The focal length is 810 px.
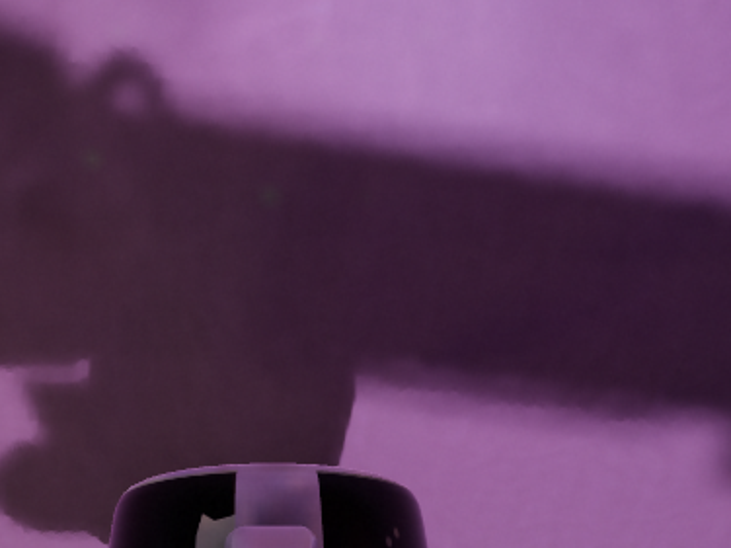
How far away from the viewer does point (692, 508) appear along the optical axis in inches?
10.32

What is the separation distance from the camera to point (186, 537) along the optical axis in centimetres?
14.9

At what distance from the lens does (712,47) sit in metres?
0.197

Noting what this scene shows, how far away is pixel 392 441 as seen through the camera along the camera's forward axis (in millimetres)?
239

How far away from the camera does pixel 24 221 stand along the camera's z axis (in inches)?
7.69

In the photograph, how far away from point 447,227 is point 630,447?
3.63 inches

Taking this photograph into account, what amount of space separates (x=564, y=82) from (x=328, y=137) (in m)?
0.056

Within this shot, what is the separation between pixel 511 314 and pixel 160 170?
0.101 m

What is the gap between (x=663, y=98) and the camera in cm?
20.1

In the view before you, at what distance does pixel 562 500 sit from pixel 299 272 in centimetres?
11.2

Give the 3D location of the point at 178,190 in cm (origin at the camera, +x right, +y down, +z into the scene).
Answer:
(-4.7, -2.1, 19.7)

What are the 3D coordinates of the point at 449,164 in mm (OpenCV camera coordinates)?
(20, -27, 202)

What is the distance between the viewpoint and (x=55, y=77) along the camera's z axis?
18.0 centimetres

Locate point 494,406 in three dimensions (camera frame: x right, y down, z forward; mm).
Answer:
(35, 38, 237)

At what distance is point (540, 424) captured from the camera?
24.2 centimetres

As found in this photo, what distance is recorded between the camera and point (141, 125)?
188 mm

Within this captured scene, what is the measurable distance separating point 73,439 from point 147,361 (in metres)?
0.036

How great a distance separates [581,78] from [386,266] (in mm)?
64
